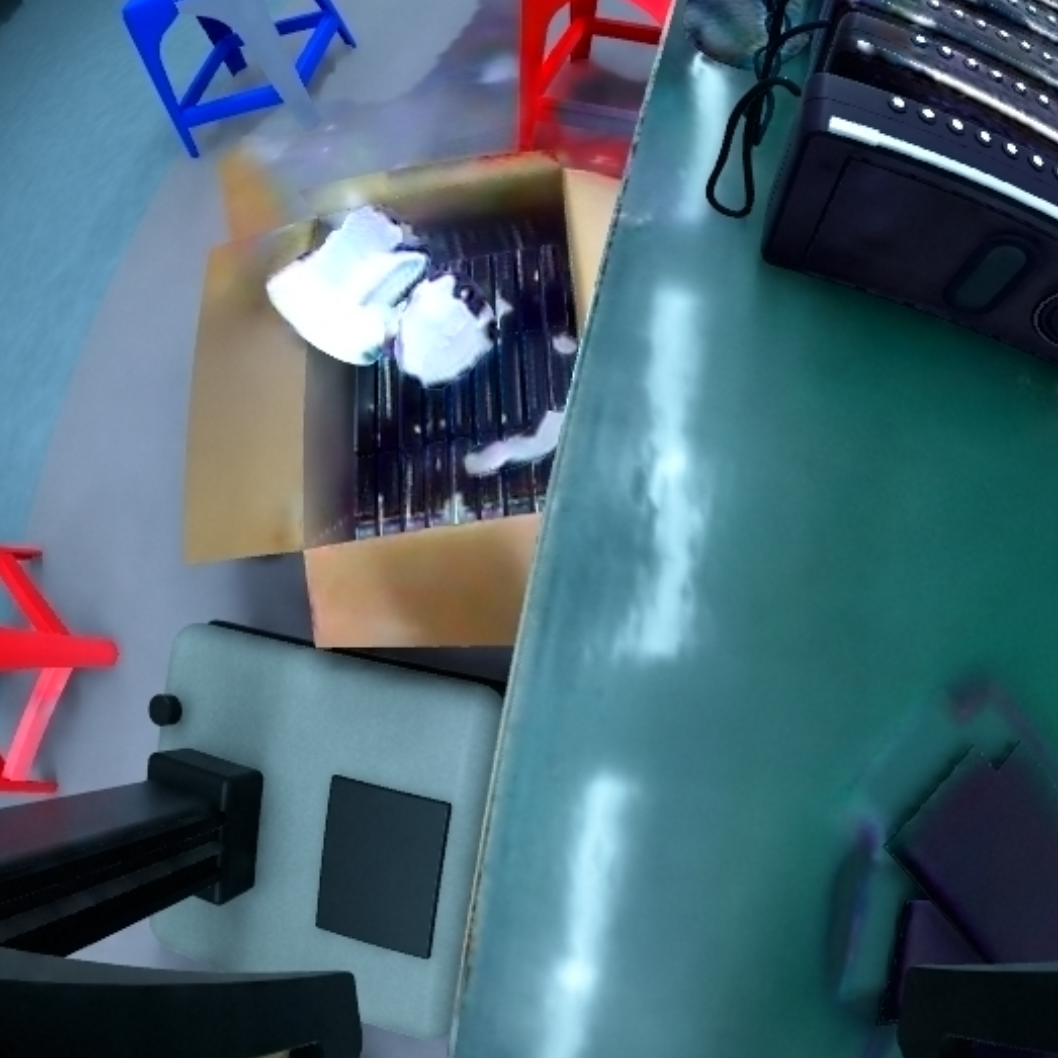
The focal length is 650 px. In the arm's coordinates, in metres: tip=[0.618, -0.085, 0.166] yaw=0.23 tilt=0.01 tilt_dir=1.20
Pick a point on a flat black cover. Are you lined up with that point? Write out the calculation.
Flat black cover: pixel (965, 864)
Going straight down, the gripper lands at: (620, 845)
Gap right in the image ≈ 0.119 m
Gap up in the image ≈ -0.013 m
Image right, in the arm's axes = (cos(yaw), sin(yaw)) = (cos(0.23), sin(0.23)) = (0.974, 0.228)
Image up, in the arm's axes = (-sin(yaw), cos(yaw)) = (-0.228, 0.974)
Move = gap right × image right + gap up × image up = 0.119 × (0.974, 0.228) + (-0.013) × (-0.228, 0.974) = (0.119, 0.014) m
Goal = tip + move = (0.618, -0.085) + (0.119, 0.014) = (0.737, -0.071) m
Distance to move = √(0.119² + 0.014²) = 0.120 m
Lined up (within 0.02 m)? 0.120 ≥ 0.02, so no
